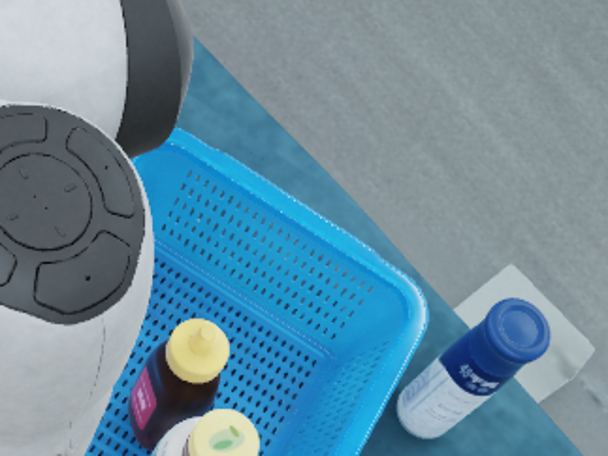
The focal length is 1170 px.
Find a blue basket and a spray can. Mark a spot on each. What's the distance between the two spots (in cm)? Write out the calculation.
Blue basket: pixel (339, 390), depth ≈ 91.3 cm
Spray can: pixel (471, 385), depth ≈ 86.6 cm
Difference in the image plane ≈ 9.3 cm
Depth difference = 91.3 - 86.6 = 4.7 cm
Distance = √(difference in the image plane² + depth difference²) = √(9.3² + 4.7²) = 10.4 cm
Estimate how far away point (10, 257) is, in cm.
35.0
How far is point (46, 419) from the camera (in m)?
0.41
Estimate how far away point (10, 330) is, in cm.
35.7
